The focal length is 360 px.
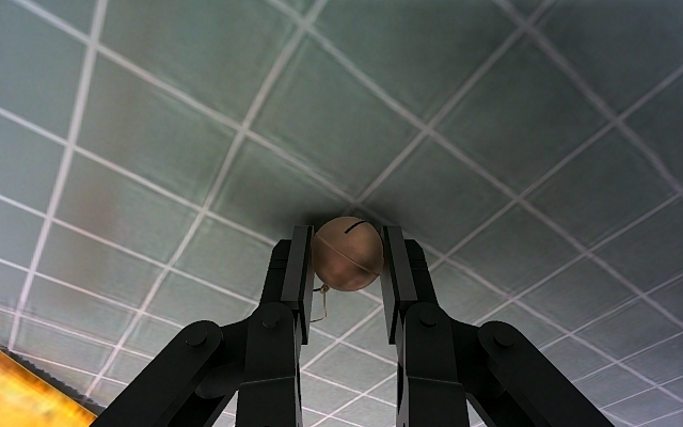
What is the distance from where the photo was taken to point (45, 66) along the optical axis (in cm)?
10.4

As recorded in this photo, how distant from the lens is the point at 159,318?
177 mm

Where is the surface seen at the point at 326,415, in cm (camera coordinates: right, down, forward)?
(-1.1, 13.8, 24.3)

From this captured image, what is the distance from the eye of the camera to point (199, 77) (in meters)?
0.106

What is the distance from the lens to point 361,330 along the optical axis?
0.184 m

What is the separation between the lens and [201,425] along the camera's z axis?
0.093 meters

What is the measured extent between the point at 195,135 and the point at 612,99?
0.434ft

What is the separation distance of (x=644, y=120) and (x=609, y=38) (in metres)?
0.032

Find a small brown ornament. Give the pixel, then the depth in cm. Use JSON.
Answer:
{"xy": [347, 247], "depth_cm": 11.8}

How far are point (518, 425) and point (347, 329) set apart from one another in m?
0.100

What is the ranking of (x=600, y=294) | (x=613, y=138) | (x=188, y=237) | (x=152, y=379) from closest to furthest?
(x=152, y=379) < (x=613, y=138) < (x=188, y=237) < (x=600, y=294)

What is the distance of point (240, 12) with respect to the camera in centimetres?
9.6

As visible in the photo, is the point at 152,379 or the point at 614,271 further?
the point at 614,271

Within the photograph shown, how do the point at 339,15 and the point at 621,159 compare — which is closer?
the point at 339,15

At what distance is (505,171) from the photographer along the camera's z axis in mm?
126

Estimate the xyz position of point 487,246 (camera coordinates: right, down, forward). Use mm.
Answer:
(60, 14, 148)

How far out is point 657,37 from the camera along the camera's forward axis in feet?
0.329

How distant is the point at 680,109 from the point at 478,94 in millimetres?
65
